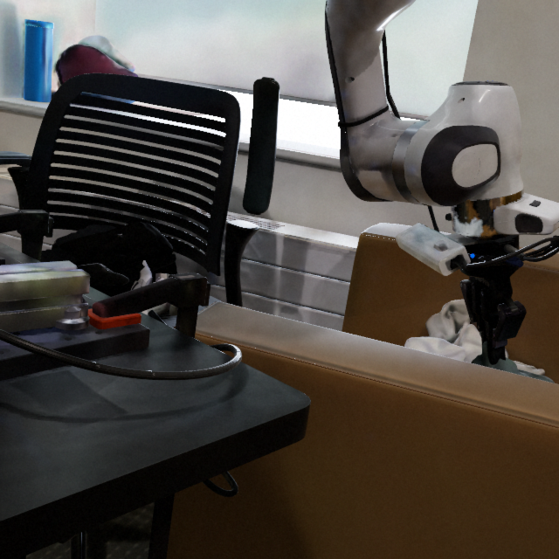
Checking: how far is the point at <41, 528> from my camera right now (cm)? Round it.
Answer:
36
Checking: how far is the blue container near <39, 93> from my camera right now (cm)? Round it.
Answer:
209
Checking: how far is the black office chair near <28, 180> from my camera right now (cm)? Round it.
Answer:
156
Checking: how far is the point at <513, 157> from my camera right now (cm)? Round it.
Answer:
86
Checking: how far is the point at <225, 422> from my camera right now (cm)? Round it.
Answer:
47
